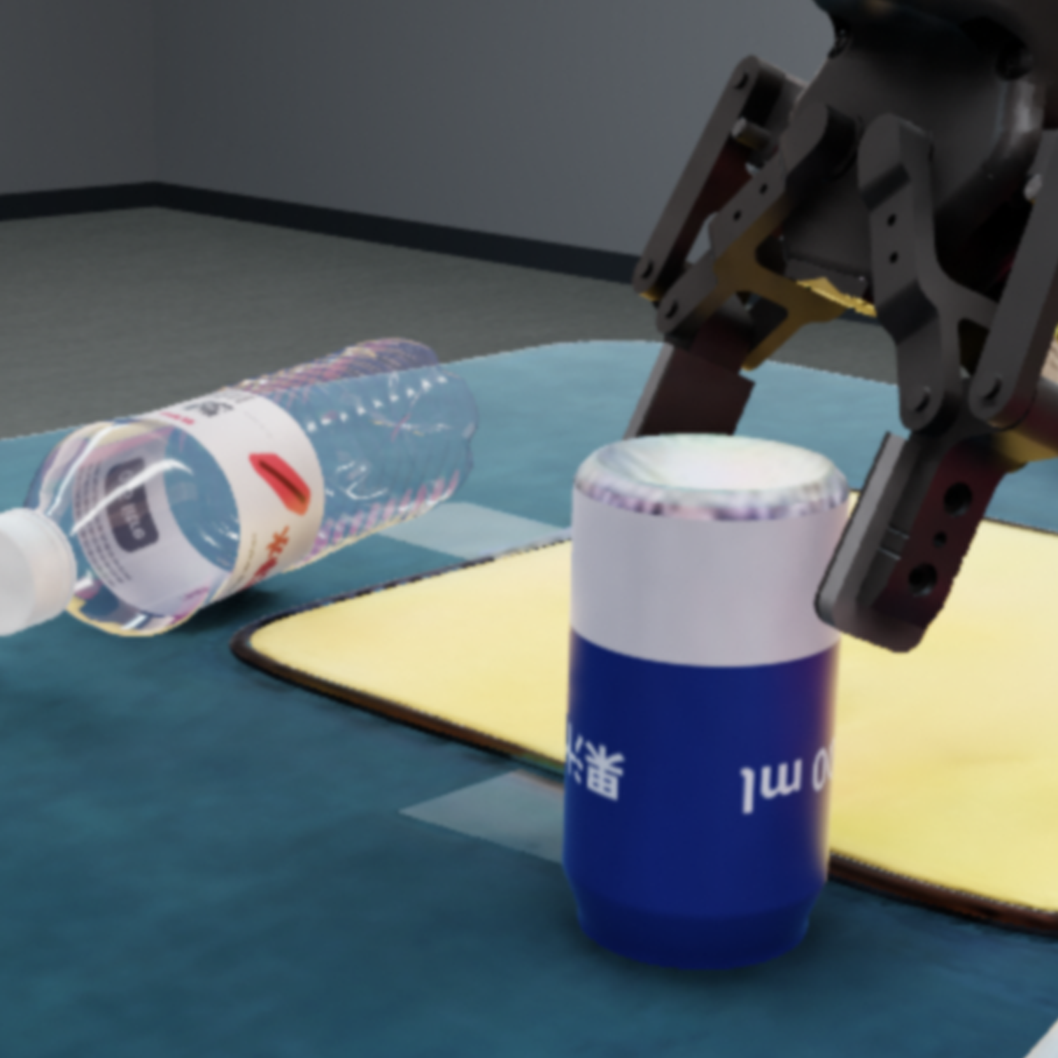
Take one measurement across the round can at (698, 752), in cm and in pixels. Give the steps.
True size ≈ 11.0 cm
Edges: (688, 969), (714, 436)
Size in pixels = √((714 - 688)² + (969 - 436)²) = 534 px
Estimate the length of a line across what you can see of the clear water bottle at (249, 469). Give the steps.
True size ≈ 5.9 cm
Edges: (220, 389), (287, 570)
Size in pixels = √((287 - 220)² + (570 - 389)²) = 193 px
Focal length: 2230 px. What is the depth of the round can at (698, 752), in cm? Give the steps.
Depth = focal length · true size / size in pixels = 2230 · 11.0 / 534 = 45.9 cm
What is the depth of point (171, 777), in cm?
54.3
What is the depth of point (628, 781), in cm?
44.3
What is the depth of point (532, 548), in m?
0.737
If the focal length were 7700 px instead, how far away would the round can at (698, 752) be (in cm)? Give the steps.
Depth = focal length · true size / size in pixels = 7700 · 11.0 / 534 = 158.6 cm
